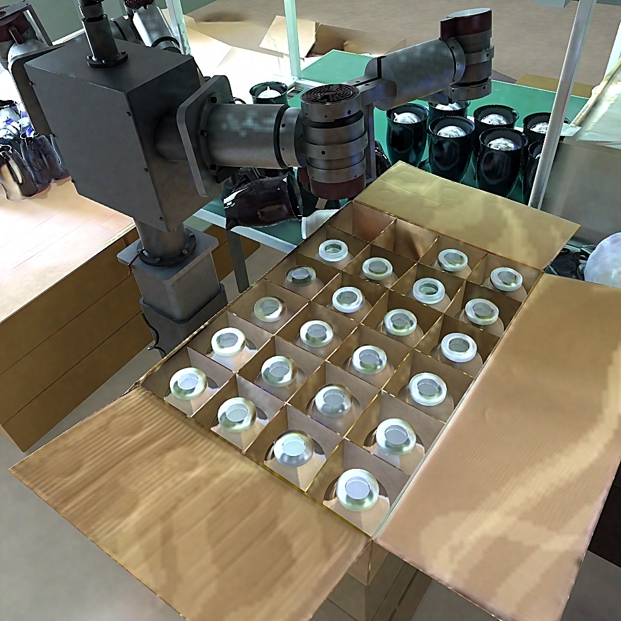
Question: What's the length of the vector from point (x=156, y=79) to the dark jug at (x=16, y=167)? [m]
Answer: ~1.49 metres

Question: Does the black tapered container at (x=446, y=156) lie farther from the camera than the dark jug at (x=16, y=167)? (yes/no)
Answer: no

Question: What's the camera's distance to the black kettle shell at (x=273, y=210)? [m]
Answer: ~1.45 metres

Question: Could you estimate how far point (x=530, y=233) is from the camera? [m]
Answer: ~1.18 metres

Question: Which one is more in the foreground, point (x=544, y=123) or point (x=350, y=468)?
Answer: point (x=350, y=468)

Question: How far away from the viewer does point (x=490, y=23) sit? [m]
Answer: ~0.94 metres

Question: For point (x=30, y=30) and point (x=156, y=79), whose distance to the camera is larger?
Answer: point (x=30, y=30)

Question: How far is point (x=62, y=349) from me, looking through this camera? [m]
Answer: ~2.01 metres

